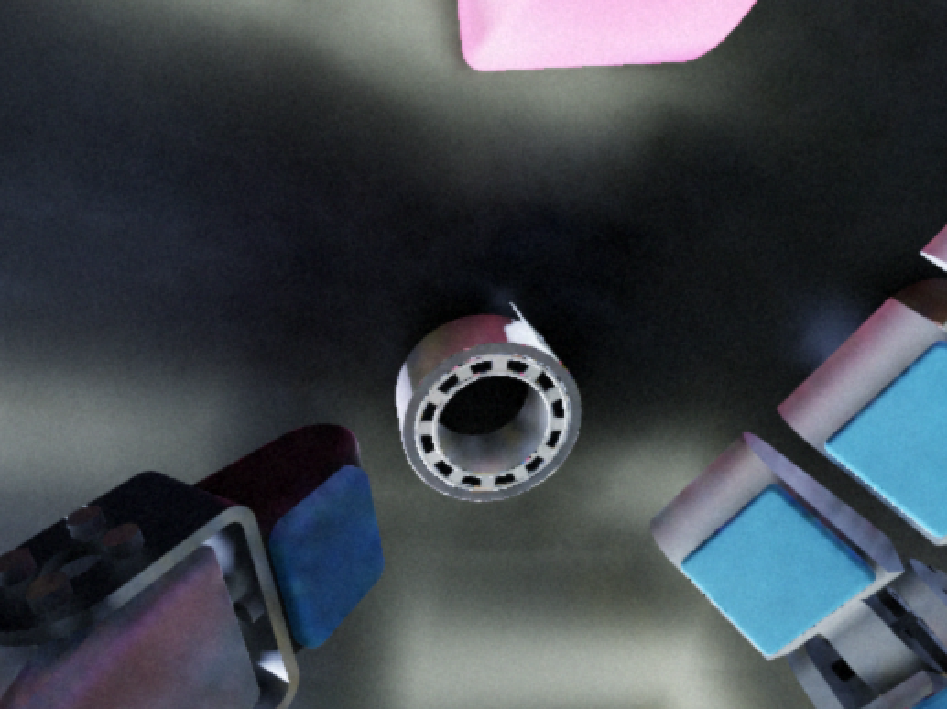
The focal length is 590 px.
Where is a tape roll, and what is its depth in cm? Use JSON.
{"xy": [475, 358], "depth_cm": 12.4}
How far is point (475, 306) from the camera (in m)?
0.138
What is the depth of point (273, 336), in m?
0.133
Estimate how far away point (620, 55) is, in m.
0.113
